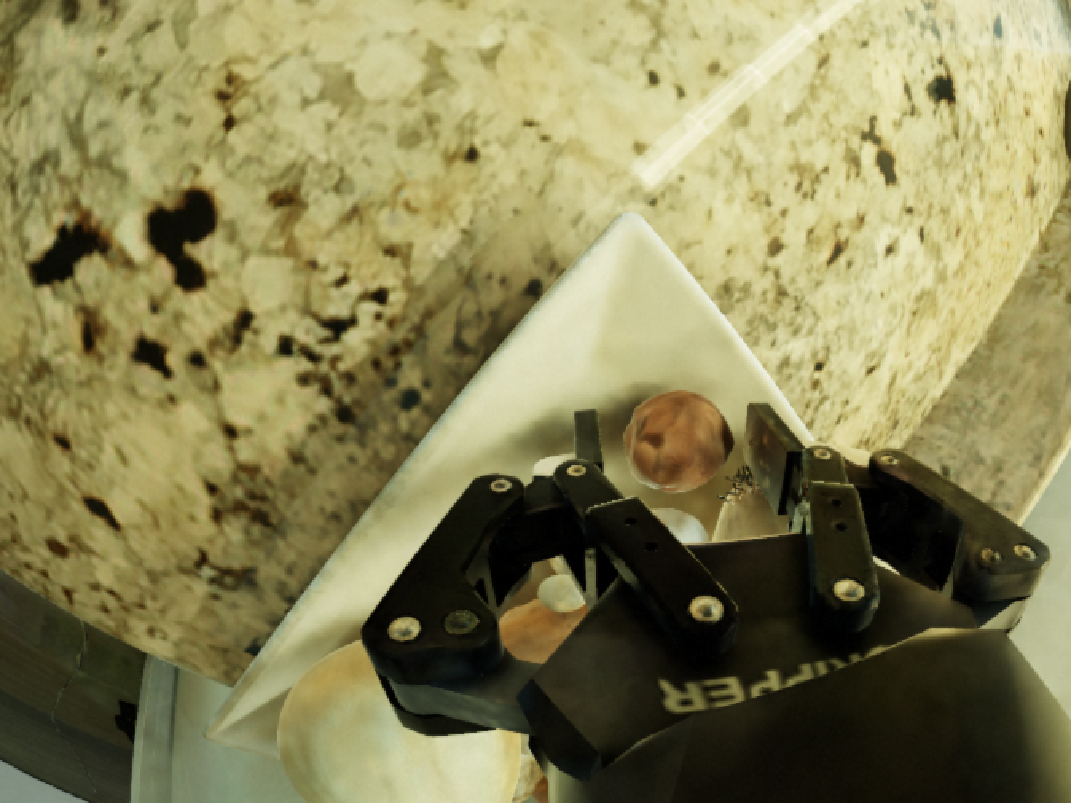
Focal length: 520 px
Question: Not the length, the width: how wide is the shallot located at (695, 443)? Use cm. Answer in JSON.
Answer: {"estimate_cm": 3.4}

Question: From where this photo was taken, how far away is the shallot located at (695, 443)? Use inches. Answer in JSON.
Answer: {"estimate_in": 6.1}

